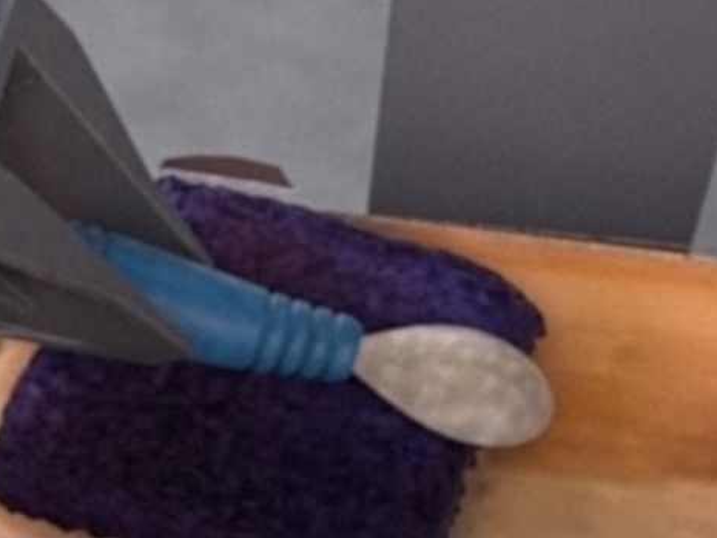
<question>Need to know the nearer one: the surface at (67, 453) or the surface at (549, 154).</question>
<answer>The surface at (67, 453)</answer>
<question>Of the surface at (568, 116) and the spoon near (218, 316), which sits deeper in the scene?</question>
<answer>The surface at (568, 116)</answer>
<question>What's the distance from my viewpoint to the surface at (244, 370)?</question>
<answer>637 mm</answer>
